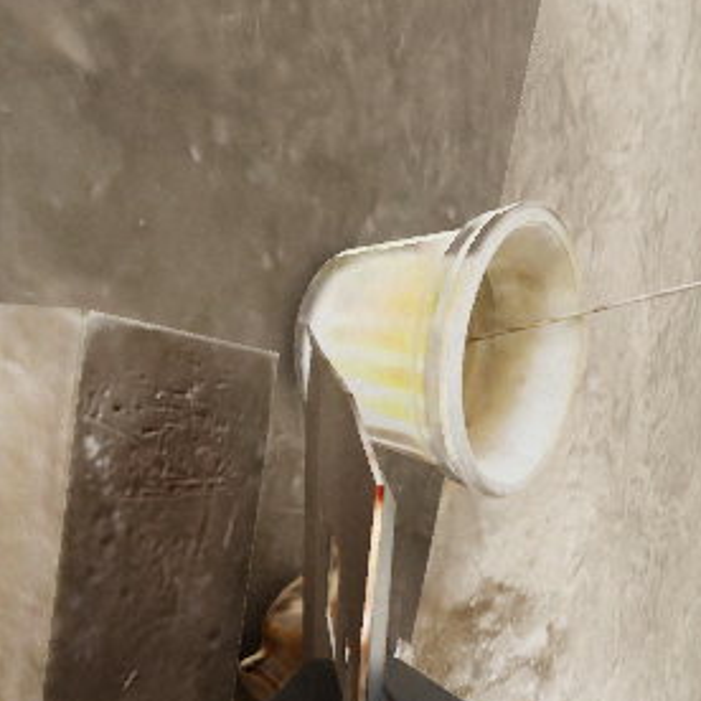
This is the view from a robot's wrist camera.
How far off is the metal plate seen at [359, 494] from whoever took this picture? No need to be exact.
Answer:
11 centimetres
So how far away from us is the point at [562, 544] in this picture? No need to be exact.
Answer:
72 centimetres
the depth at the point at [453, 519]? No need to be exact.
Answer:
54 centimetres
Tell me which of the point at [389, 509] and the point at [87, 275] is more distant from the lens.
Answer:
the point at [87, 275]
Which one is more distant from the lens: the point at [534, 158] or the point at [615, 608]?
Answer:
the point at [615, 608]
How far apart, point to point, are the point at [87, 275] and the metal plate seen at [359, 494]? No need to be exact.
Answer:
17 centimetres
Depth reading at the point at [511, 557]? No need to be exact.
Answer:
63 centimetres
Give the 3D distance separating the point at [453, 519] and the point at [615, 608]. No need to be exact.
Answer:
42 centimetres
